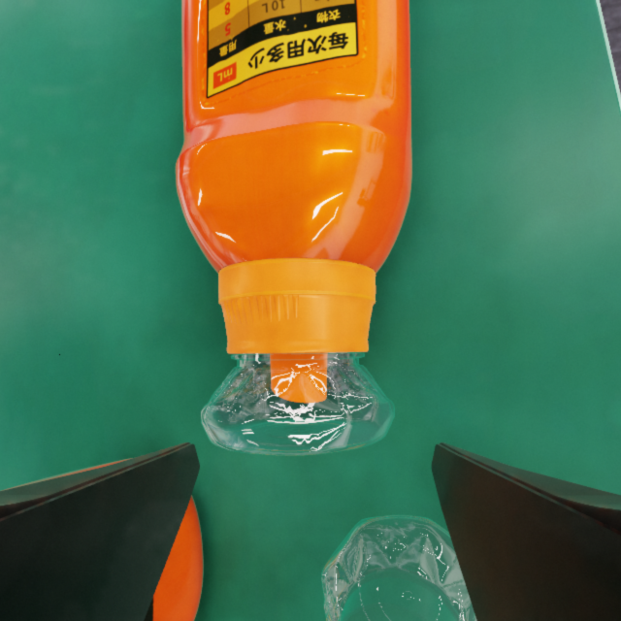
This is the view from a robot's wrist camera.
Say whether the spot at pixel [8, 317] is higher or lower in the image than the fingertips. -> higher
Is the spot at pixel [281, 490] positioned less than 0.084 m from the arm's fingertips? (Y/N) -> Y
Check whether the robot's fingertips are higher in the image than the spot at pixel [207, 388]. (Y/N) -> N
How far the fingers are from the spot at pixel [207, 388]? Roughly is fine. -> approximately 8 cm
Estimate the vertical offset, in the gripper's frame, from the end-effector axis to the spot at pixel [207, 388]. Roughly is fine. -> 3 cm down
